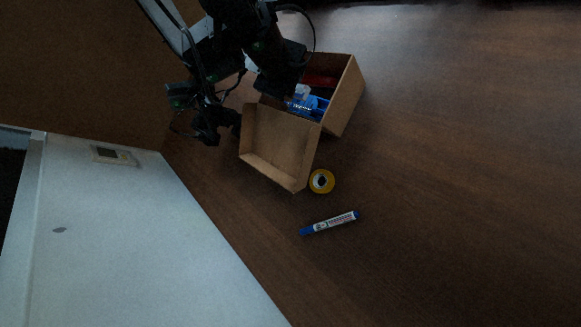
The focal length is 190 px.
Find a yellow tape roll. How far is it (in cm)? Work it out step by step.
Location: (312, 177)
Edges: (309, 181), (334, 181)
Span in the image = 334 - 309 = 25 px
Real span ≈ 5.7 cm
Distance = focal length · real span / span in the image = 190 · 5.7 / 25 = 43.3 cm
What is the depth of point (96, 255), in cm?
36.1
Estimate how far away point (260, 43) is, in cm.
23.6
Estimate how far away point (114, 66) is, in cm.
71.6
